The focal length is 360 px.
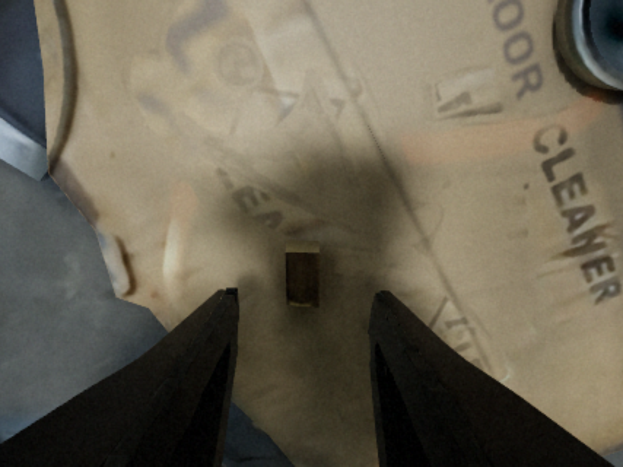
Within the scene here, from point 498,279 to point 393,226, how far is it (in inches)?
1.68

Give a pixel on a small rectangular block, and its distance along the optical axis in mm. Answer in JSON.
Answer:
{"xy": [307, 282], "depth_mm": 115}

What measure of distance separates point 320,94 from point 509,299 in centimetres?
9.7

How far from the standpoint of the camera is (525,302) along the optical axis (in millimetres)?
131

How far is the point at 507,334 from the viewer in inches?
5.33

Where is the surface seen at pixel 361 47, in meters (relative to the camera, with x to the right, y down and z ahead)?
(0.014, -0.053, 0.103)

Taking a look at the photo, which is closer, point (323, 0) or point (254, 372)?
point (323, 0)

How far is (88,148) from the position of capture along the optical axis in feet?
0.367

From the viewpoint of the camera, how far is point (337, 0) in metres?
0.099

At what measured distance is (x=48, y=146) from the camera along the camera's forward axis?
0.366ft

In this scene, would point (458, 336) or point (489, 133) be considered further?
point (458, 336)

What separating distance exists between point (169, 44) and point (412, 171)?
0.081m

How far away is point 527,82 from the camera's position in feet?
0.350

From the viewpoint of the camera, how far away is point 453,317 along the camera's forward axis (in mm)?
133

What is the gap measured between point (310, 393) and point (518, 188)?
4.18 inches

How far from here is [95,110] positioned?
10.8 centimetres

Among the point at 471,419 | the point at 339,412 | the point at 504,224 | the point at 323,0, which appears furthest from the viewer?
the point at 339,412

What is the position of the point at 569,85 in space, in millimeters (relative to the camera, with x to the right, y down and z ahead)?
(75, -43, 107)
